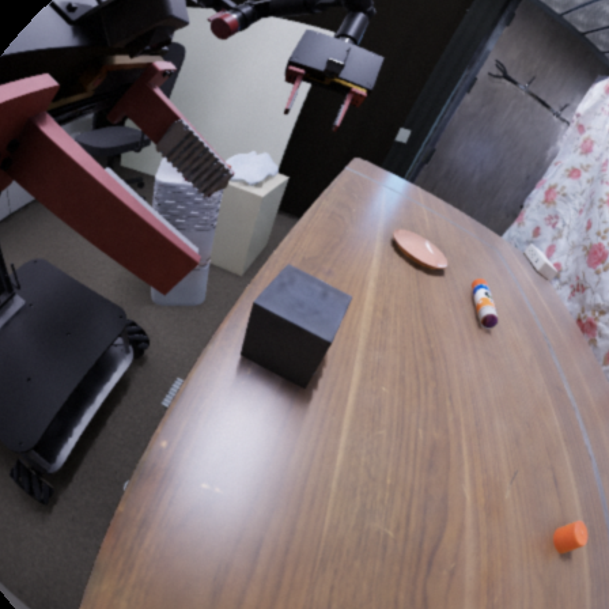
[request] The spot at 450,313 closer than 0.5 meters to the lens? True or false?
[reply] true
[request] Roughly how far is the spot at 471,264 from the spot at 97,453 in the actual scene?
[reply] about 1.198 meters
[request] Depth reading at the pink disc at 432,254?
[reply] about 0.457 meters
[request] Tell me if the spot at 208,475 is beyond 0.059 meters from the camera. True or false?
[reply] true
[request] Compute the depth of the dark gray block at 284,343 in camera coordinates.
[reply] about 0.185 meters
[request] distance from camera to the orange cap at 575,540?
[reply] about 0.119 meters
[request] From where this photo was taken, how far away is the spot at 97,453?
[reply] about 0.767 meters
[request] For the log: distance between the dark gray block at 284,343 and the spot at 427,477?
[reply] about 0.138 meters
